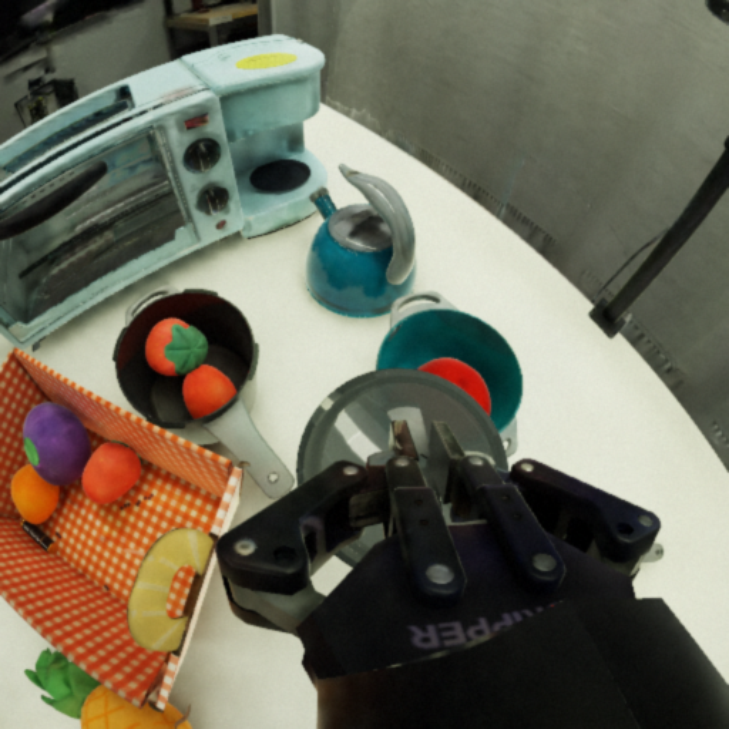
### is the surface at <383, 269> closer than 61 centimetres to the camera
Yes

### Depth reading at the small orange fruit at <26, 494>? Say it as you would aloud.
Twenty-two centimetres

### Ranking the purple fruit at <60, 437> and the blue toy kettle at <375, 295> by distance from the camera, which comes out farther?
The blue toy kettle

